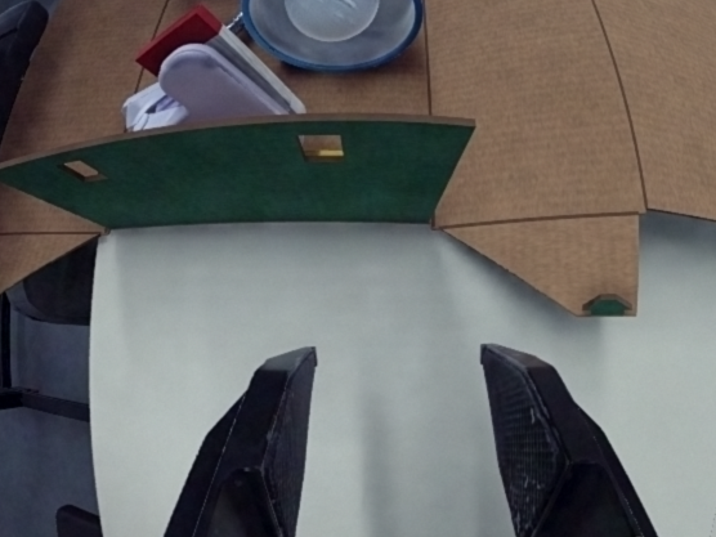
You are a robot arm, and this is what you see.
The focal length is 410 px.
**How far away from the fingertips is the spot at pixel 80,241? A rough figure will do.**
20 centimetres

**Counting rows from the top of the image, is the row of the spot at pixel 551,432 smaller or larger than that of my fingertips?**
Larger

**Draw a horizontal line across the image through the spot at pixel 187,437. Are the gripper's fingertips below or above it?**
Above

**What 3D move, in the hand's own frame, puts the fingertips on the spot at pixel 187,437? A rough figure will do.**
Left: 10 centimetres, down: 9 centimetres, forward: 5 centimetres

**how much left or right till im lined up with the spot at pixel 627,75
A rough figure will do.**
Right: 12 centimetres

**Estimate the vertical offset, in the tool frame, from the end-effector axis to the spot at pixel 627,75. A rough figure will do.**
Up: 10 centimetres

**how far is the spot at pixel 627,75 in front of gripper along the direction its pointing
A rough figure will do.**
10 centimetres

